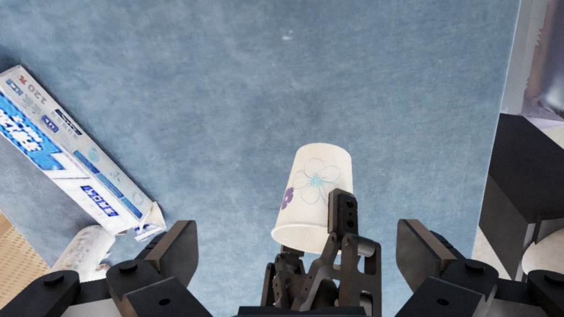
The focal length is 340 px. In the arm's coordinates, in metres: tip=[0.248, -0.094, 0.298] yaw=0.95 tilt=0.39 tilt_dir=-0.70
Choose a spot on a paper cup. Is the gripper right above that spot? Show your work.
Paper cup: at (305, 202)
Where the gripper would land: (298, 58)
Error right in the picture: about 0.007 m
Error up in the picture: about -0.069 m
Picture right, in the arm's axes = (cos(yaw), sin(yaw)) = (cos(0.95), sin(0.95)) = (0.582, 0.813)
Picture up, in the arm's axes = (-sin(yaw), cos(yaw)) = (-0.813, 0.582)
Move = error right * picture right + error up * picture up = 0.007 * (0.582, 0.813) + (-0.069) * (-0.813, 0.582) = (0.060, -0.034) m
Goal = tip + move = (0.248, -0.094) + (0.060, -0.034) = (0.308, -0.128) m
Distance to move = sqrt(0.060^2 + (-0.034)^2) = 0.069 m
Lined up (within 0.02 m)? 0.069 >= 0.02, so no
